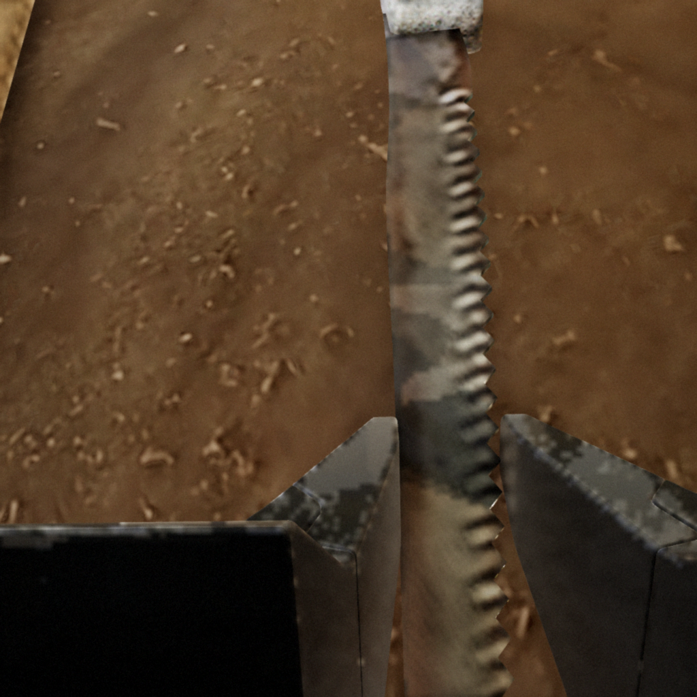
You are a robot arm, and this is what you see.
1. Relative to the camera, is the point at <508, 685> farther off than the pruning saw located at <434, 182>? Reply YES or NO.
NO
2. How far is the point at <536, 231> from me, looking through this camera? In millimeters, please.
around 194 millimeters
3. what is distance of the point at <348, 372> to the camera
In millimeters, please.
around 185 millimeters
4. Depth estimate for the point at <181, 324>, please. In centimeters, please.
around 20 centimeters
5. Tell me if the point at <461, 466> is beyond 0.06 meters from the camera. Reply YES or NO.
YES
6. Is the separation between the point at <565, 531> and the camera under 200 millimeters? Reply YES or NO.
YES
